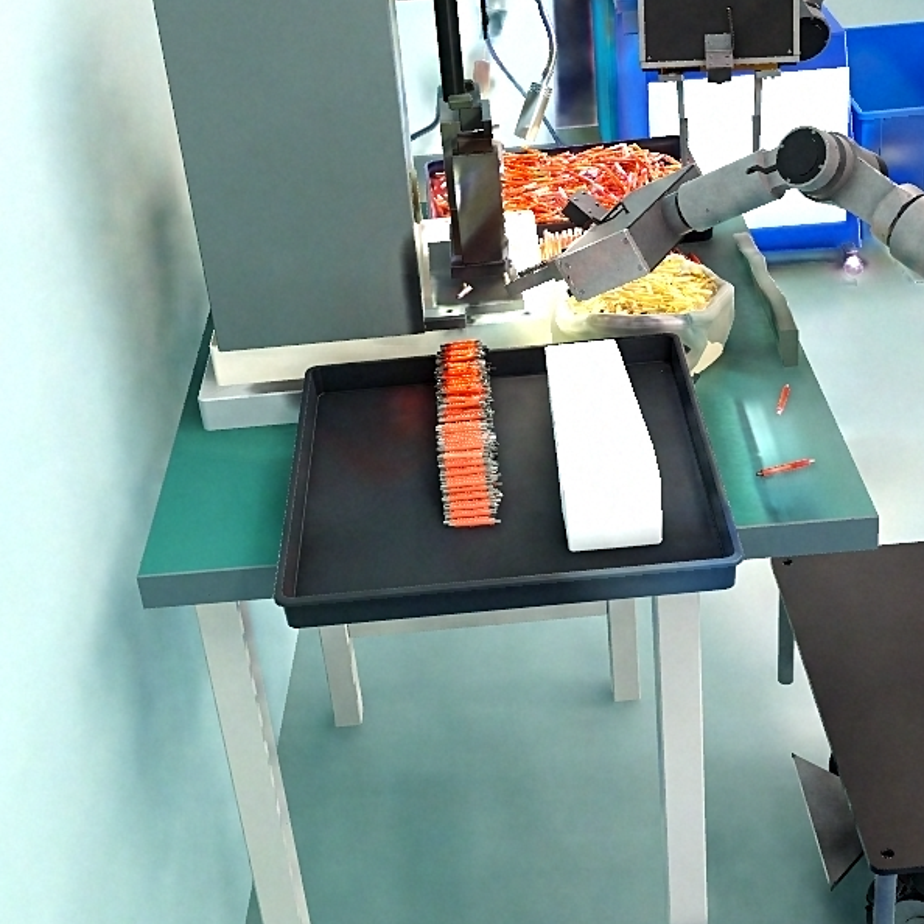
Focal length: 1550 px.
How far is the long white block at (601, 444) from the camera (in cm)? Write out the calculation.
True size: about 7.3 cm
Opposite edges: (557, 450), (649, 439)
Size in the image = sqrt((649 - 557)^2 + (450 - 439)^2) = 93 px
Depth = focal length * true size / size in the image = 1550 * 7.3 / 93 = 121.7 cm
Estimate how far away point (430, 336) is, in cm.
143.6
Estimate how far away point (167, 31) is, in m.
1.283
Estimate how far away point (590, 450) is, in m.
1.194
